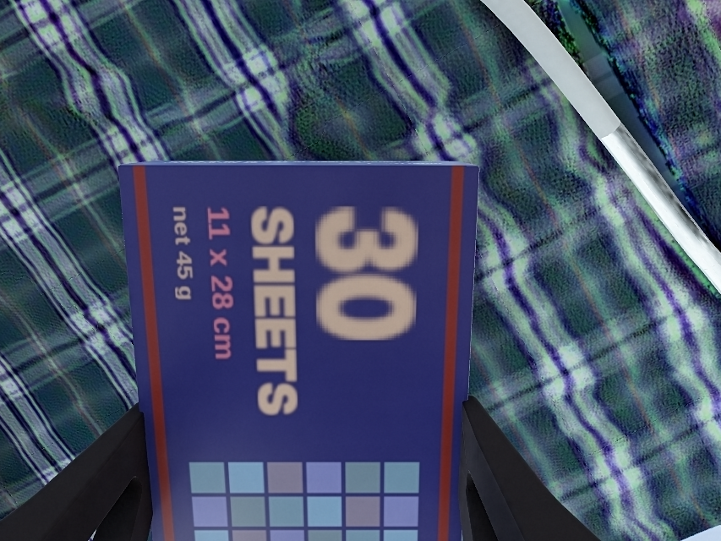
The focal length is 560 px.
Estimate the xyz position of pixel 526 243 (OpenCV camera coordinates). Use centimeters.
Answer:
(4.8, -0.8, 16.4)

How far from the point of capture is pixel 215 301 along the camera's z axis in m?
0.11

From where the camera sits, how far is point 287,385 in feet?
0.37

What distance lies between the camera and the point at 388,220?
4.12 inches

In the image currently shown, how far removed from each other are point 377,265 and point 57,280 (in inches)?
4.21

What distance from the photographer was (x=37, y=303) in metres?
0.17

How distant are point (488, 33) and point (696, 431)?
5.48 inches

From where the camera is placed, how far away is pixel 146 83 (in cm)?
15.4

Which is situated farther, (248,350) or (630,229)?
(630,229)

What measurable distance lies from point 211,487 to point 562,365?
10.9 centimetres

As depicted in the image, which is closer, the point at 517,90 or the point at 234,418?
the point at 234,418

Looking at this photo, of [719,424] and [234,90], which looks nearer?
[234,90]

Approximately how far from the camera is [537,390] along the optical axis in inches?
6.89

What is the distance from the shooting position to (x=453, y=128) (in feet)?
0.52

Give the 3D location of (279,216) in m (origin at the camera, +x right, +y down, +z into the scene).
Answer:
(-0.015, -0.010, 0.104)

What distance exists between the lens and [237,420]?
0.372ft

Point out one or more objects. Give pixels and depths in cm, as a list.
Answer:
- white cord (716,270): 15.9 cm

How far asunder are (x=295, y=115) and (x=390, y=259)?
0.06 metres
